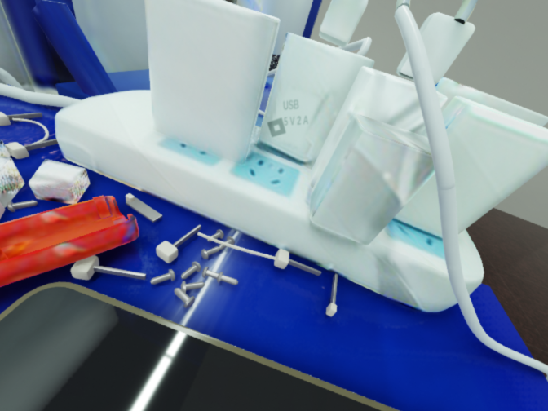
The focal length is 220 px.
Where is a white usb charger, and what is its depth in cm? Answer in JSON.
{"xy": [235, 48], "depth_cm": 8.7}
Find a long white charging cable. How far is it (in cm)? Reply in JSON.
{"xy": [449, 218], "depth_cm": 6.2}
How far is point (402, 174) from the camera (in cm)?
7.3
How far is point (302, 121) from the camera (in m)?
0.122
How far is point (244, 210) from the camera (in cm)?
10.7
